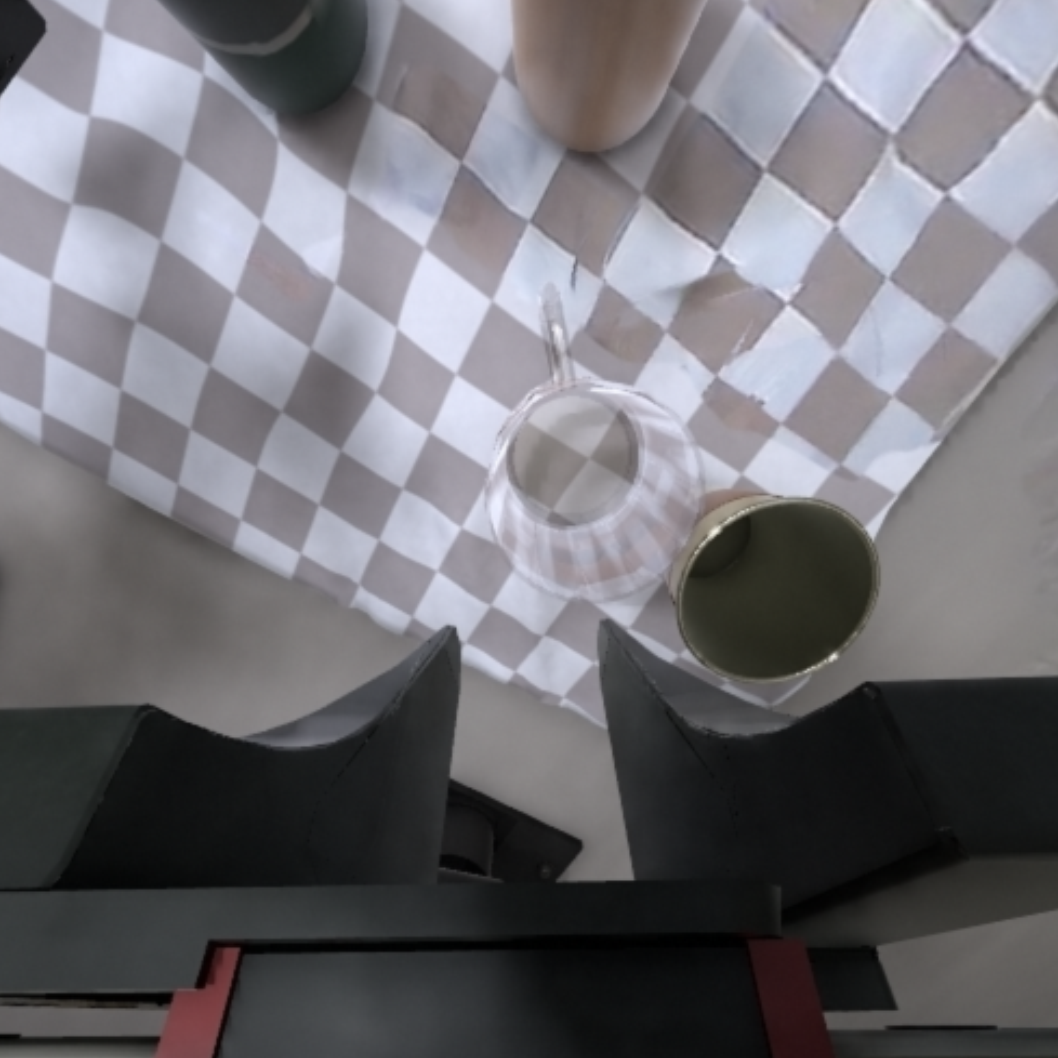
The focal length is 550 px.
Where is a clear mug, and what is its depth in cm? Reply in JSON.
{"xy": [622, 507], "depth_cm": 29.7}
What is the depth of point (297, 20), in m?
0.201
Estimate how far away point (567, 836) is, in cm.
47.8
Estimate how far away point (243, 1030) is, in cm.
2.6
